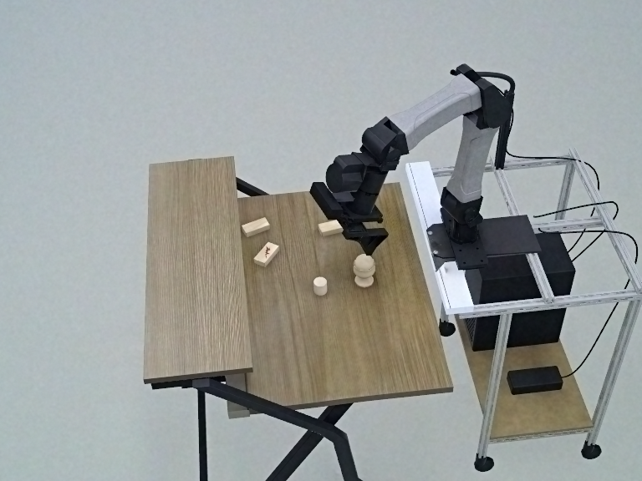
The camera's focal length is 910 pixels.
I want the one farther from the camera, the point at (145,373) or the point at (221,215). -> the point at (221,215)
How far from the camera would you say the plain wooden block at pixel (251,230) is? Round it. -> 2.1 metres
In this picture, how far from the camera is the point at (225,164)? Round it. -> 2.1 metres
